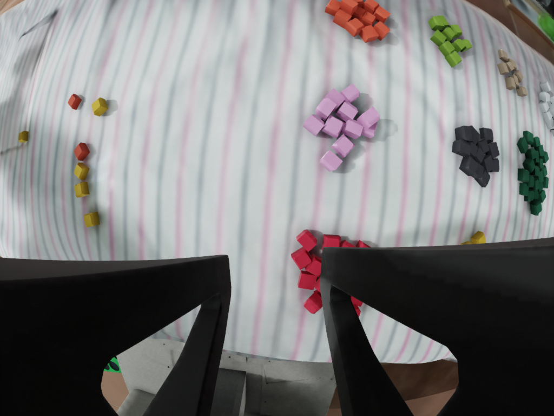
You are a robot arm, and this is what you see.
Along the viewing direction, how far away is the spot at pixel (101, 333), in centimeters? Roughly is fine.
2 centimeters
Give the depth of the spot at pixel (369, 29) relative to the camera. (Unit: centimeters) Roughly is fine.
13 centimeters
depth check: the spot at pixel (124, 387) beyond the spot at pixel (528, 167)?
Yes
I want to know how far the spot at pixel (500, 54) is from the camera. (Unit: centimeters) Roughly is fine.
12 centimeters
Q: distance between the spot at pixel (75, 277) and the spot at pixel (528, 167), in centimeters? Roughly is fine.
28 centimeters
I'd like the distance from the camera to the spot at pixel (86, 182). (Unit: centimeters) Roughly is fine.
14 centimeters
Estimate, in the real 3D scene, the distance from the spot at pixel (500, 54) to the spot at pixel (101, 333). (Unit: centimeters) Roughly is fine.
30 centimeters
